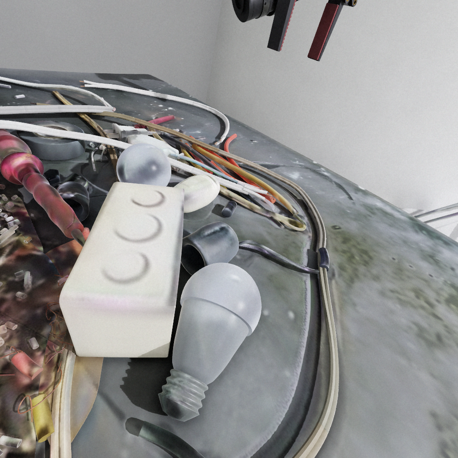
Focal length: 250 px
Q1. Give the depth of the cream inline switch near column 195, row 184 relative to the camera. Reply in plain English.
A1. The cream inline switch near column 195, row 184 appears at a camera distance of 25.1 centimeters.

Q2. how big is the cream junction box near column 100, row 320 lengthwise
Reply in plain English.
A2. Judging from the image, the cream junction box near column 100, row 320 is about 10.8 centimeters long.

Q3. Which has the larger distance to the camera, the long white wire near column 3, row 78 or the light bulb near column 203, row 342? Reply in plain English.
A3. Comparing the light bulb near column 203, row 342 and the long white wire near column 3, row 78, the more distant object is the long white wire.

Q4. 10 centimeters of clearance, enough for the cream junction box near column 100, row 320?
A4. yes

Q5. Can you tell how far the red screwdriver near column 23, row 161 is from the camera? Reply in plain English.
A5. Measured from the camera, the red screwdriver near column 23, row 161 is 20.6 centimeters away.

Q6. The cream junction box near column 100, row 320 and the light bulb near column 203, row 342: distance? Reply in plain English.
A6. Taking depth into account, the cream junction box near column 100, row 320 and the light bulb near column 203, row 342 are 5.0 centimeters apart.

